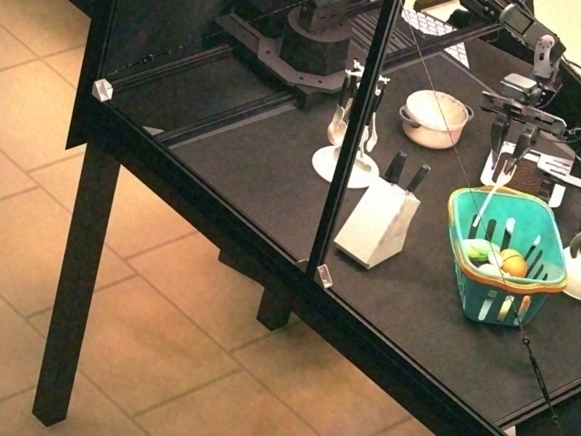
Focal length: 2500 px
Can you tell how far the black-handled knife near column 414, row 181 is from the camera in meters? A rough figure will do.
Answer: The camera is 4.2 meters from the black-handled knife near column 414, row 181.
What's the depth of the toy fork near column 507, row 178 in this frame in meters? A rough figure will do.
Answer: That's 4.2 meters.
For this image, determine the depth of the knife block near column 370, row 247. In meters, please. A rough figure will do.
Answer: 4.2 meters, roughly.
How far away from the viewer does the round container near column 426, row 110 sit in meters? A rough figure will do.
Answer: Its depth is about 4.7 meters.
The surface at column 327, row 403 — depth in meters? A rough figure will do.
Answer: It's about 5.2 meters away.
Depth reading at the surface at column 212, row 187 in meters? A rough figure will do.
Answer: It's roughly 4.3 meters from the lens.
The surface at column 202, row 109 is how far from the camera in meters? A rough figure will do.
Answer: That's 4.6 meters.
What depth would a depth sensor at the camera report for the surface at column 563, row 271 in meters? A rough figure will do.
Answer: Its depth is about 4.2 meters.
